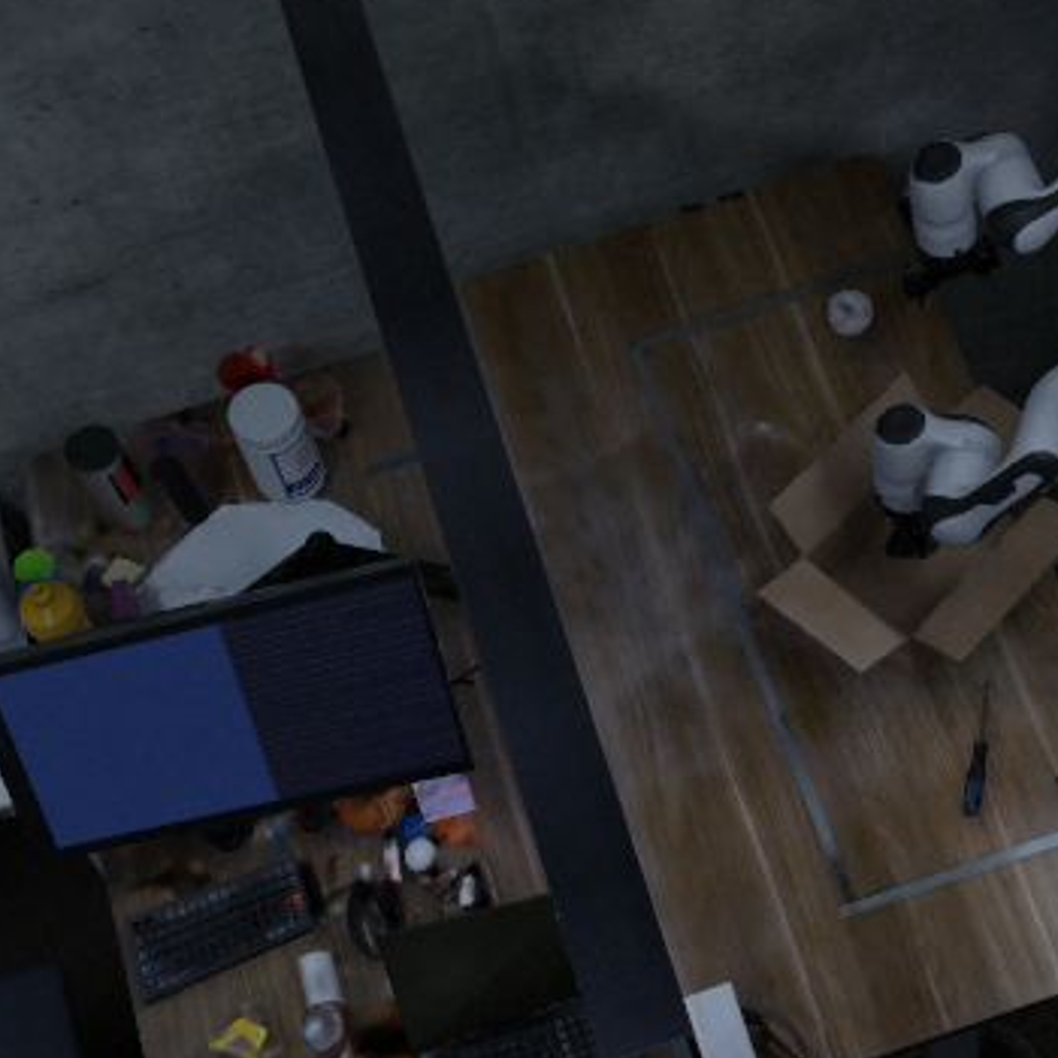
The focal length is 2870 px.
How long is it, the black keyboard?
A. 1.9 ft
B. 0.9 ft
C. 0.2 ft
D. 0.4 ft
B
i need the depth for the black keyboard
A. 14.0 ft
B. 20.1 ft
A
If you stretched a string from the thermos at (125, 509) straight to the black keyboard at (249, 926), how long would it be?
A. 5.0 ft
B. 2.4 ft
B
